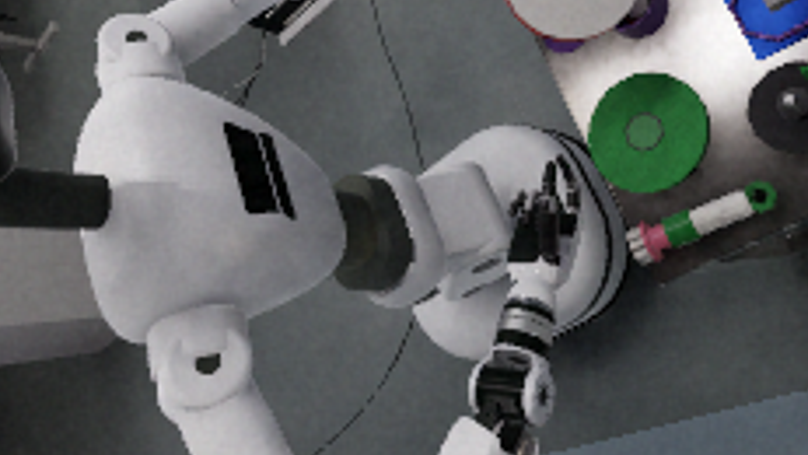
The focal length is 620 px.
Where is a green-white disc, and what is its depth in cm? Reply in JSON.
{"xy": [627, 166], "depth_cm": 72.3}
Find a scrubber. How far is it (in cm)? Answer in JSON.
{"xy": [722, 208], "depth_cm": 64.4}
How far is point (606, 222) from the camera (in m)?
1.314
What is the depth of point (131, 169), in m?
0.663
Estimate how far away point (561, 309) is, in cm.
128.0
